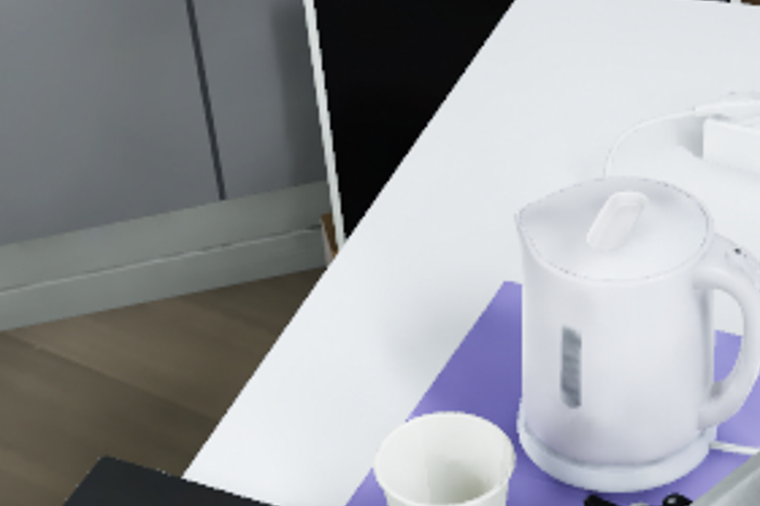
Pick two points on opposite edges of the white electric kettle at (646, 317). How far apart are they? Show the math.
Physical size: about 19.2 cm
Edges: (640, 176), (652, 459)
Apparent size = sqrt((652 - 640)^2 + (459 - 176)^2) = 283 px
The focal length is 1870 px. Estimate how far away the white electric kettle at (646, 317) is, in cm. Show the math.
Distance = focal length * physical size / apparent size = 1870 * 19.2 / 283 = 126.9 cm
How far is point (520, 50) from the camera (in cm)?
173.1
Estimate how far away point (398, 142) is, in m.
2.439
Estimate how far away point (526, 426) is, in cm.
134.0
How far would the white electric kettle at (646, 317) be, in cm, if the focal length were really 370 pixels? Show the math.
Distance = focal length * physical size / apparent size = 370 * 19.2 / 283 = 25.1 cm
